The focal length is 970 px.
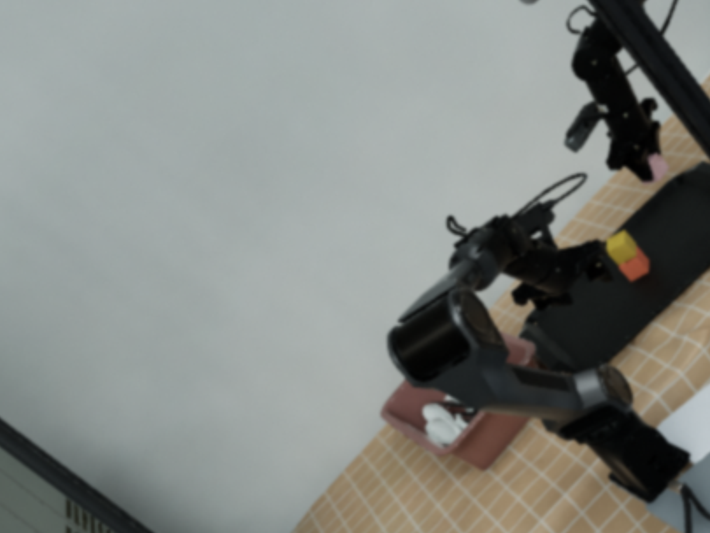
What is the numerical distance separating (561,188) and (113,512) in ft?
3.77

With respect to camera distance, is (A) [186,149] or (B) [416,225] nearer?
(A) [186,149]

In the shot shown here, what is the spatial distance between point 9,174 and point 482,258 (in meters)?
0.88

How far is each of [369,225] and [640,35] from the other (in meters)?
0.82

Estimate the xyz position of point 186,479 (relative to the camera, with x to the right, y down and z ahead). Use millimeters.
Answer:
(-303, 384, 1738)

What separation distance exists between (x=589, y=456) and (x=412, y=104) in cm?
76.3

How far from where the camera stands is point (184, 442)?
1729mm

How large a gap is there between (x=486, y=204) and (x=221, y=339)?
1.834ft

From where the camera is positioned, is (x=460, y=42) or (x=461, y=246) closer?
(x=461, y=246)

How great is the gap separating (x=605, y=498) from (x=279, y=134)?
840 millimetres

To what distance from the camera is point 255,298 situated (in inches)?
68.36

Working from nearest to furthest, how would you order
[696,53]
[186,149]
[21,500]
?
[21,500]
[186,149]
[696,53]

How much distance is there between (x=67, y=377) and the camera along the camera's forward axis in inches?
65.32

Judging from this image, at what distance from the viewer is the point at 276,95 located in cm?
170.7

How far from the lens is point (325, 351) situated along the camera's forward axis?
1.78m

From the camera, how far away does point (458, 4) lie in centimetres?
178.3

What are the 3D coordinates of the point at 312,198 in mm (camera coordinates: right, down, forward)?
(-75, -120, 1746)

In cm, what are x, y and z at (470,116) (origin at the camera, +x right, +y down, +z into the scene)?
(21.6, -27.9, 181.4)

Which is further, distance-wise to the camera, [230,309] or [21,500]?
[230,309]

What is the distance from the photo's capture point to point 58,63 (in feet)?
5.26

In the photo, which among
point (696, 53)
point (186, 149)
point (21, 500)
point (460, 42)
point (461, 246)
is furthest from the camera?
point (696, 53)

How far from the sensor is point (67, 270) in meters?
1.64

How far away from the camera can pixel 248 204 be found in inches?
67.48
